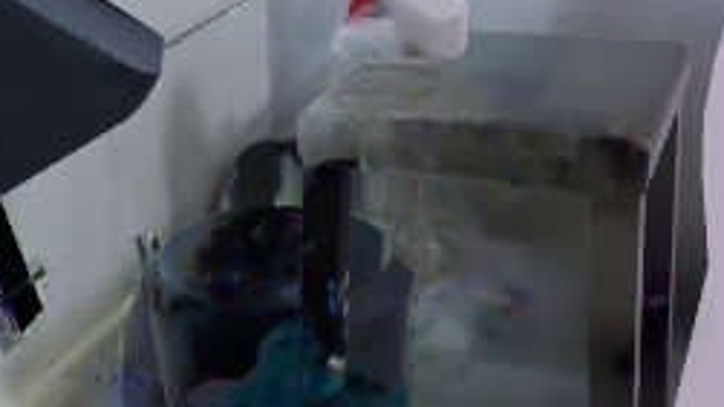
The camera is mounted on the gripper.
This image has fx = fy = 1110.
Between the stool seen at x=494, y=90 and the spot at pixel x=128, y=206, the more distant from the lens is the spot at pixel x=128, y=206.
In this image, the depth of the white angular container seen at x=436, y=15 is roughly 0.784 metres.
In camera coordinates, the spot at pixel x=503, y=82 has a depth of 0.845 metres.
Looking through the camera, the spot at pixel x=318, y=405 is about 0.896 metres away.
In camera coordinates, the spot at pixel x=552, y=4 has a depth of 1.178 metres.
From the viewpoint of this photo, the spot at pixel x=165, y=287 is 1.001 metres away.
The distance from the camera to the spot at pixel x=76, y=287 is 0.972 metres.
